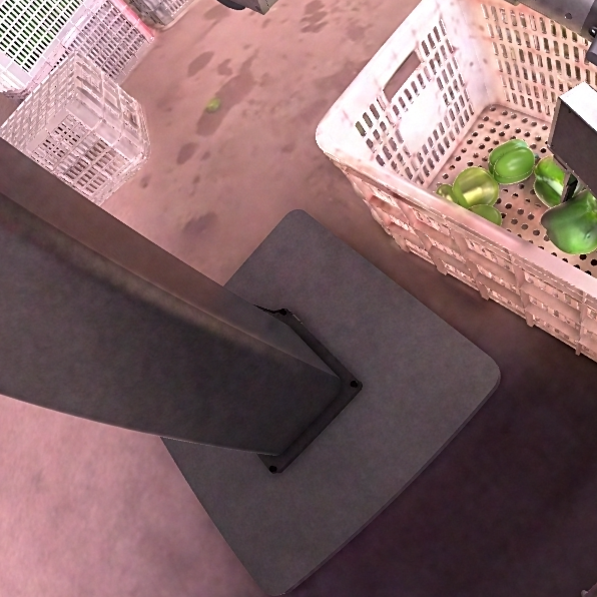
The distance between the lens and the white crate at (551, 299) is forty-eight centimetres.
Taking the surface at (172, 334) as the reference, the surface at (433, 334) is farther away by twenty-five centimetres.
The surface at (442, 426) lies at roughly sixty-two centimetres from the camera.
